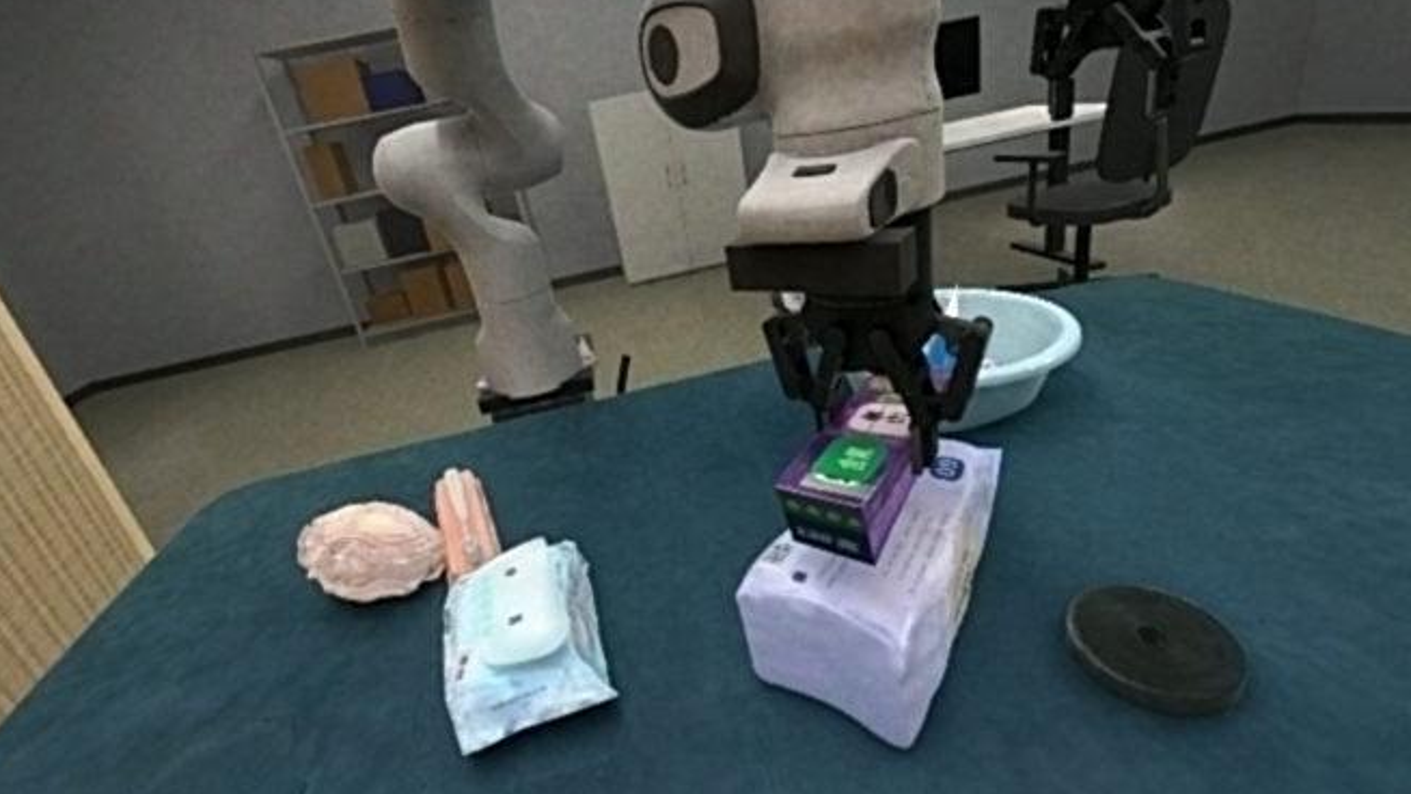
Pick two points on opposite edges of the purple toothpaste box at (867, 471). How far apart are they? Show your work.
True size ≈ 7.0 cm
Edge pixels: (809, 444), (910, 491)
Size in pixels = √((910 − 809)² + (491 − 444)²) = 111 px
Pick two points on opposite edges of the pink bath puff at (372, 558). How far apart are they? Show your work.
True size ≈ 8.5 cm
Edge pixels: (367, 505), (377, 597)
Size in pixels = √((377 − 367)² + (597 − 505)²) = 93 px
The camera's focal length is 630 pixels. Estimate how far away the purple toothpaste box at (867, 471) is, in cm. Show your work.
Distance from the camera = focal length × true size ÷ size in pixels = 630 × 7.0 ÷ 111 = 39.7 cm
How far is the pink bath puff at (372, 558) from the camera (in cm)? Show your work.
Distance from the camera = focal length × true size ÷ size in pixels = 630 × 8.5 ÷ 93 = 57.6 cm
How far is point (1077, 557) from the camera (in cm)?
47.4
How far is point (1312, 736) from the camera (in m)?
0.334
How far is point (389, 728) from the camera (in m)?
0.448
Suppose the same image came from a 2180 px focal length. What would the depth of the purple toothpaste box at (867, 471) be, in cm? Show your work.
Distance from the camera = focal length × true size ÷ size in pixels = 2180 × 7.0 ÷ 111 = 137.5 cm
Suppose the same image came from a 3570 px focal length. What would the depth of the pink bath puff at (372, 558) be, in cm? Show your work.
Distance from the camera = focal length × true size ÷ size in pixels = 3570 × 8.5 ÷ 93 = 326.3 cm
